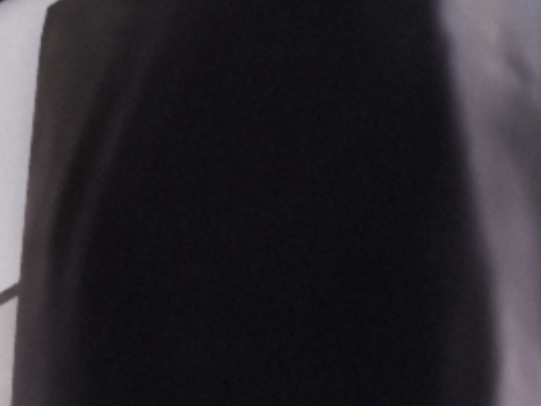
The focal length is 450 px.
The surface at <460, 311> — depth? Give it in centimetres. 9.0
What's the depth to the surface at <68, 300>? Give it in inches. 4.5
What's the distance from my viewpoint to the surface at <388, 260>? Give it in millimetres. 94
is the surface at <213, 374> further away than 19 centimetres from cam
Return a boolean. False
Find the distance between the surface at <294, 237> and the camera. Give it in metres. 0.100
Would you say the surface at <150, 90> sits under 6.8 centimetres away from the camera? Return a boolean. False
